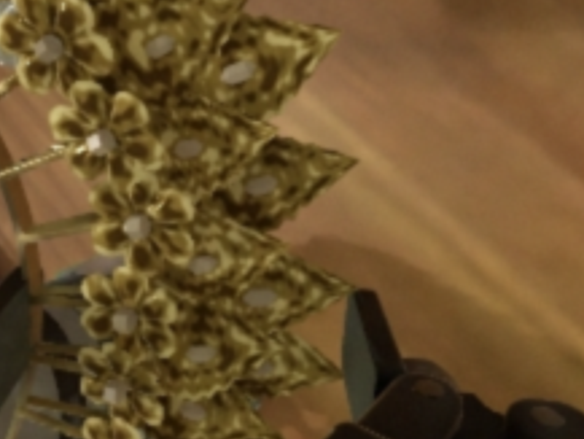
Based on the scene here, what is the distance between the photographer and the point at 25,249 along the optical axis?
0.140 metres

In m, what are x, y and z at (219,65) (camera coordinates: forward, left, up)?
(0.126, 0.016, 0.033)

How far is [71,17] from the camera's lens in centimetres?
11.1

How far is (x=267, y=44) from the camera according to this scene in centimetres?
12.6

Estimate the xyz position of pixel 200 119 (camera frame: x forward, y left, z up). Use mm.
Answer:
(129, 20, 22)

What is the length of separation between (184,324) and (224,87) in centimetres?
5.5

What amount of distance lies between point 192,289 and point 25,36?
66 millimetres

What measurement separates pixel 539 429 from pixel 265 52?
3.26 inches

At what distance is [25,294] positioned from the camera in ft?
0.465

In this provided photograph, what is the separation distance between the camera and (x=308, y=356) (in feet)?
0.513

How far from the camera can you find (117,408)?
147mm

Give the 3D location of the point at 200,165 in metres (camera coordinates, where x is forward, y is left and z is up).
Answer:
(0.133, 0.021, 0.012)

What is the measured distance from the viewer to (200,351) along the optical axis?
14.3 centimetres

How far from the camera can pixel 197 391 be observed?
14.9 cm

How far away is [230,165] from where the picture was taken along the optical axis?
0.133 m
